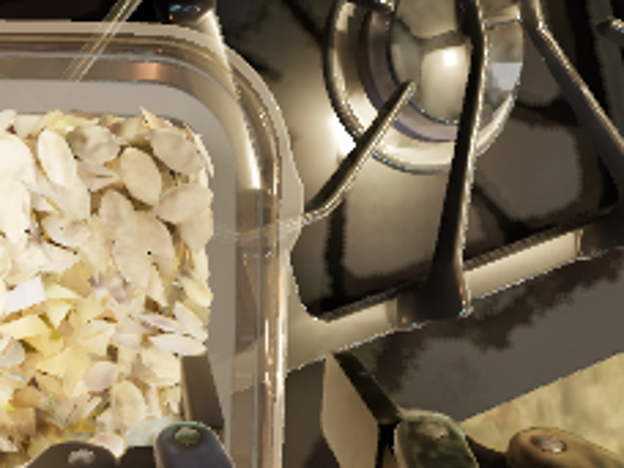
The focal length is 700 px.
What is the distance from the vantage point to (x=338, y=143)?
0.337 meters

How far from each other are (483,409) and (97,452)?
28.9 centimetres

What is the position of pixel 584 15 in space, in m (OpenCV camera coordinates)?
(0.131, -0.107, 0.398)

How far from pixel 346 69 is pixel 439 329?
0.132 m

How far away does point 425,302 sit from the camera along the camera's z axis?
0.311 metres

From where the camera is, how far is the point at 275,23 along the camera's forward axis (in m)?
0.326

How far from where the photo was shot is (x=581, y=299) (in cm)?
39.5

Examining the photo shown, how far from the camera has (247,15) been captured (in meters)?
0.320

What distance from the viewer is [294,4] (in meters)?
0.330

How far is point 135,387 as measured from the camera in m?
0.215

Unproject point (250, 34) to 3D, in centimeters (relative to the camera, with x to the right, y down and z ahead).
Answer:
(-2.9, -8.7, 32.1)

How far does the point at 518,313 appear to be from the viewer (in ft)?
1.240

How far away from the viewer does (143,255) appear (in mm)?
199

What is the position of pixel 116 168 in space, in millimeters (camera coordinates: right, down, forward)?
(-55, -19, 193)
